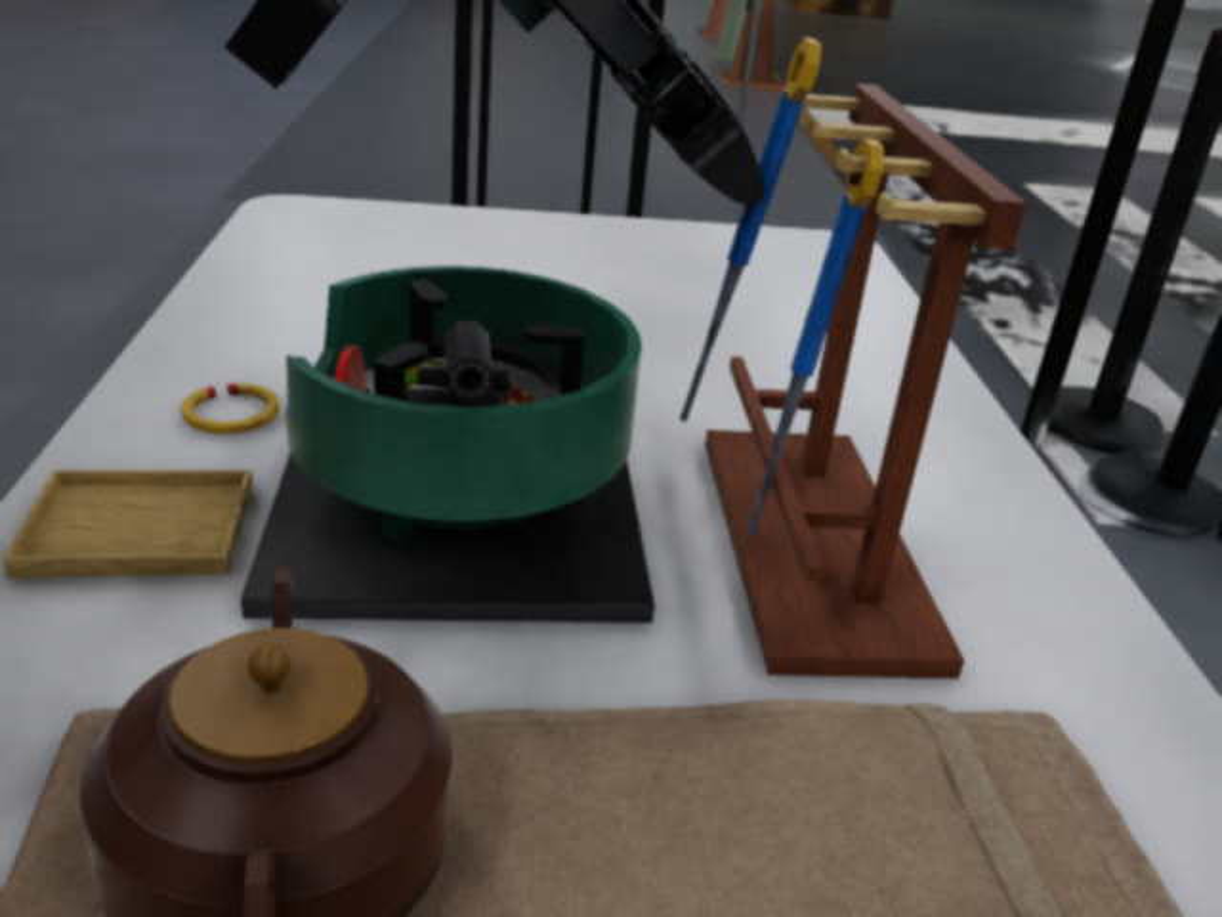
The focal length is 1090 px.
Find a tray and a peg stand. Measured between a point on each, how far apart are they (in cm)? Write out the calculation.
Tray: pixel (100, 520), depth ≈ 55.0 cm
Peg stand: pixel (858, 575), depth ≈ 53.0 cm
Difference across the image ≈ 37.7 cm
Depth difference = 55.0 - 53.0 = 2.0 cm
Straight-line distance = √(difference across the image² + depth difference²) = √(37.7² + 2.0²) = 37.8 cm
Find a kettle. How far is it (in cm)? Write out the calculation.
Pixel: (186, 820)
Edges: (95, 742), (450, 742)
Apparent size = 450 - 95 = 355 px
Real size ≈ 11.0 cm
Distance = focal length × real size / apparent size = 1090 × 11.0 / 355 = 33.8 cm
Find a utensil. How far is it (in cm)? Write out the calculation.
Pixel: (778, 146)
Edges: (686, 420), (813, 40)
Apparent size = √((813 - 686)² + (420 - 40)²) = 401 px
Real size ≈ 19.7 cm
Distance = focal length × real size / apparent size = 1090 × 19.7 / 401 = 53.5 cm
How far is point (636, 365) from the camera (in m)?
0.53
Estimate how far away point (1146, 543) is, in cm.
215.7
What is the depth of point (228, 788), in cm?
32.0
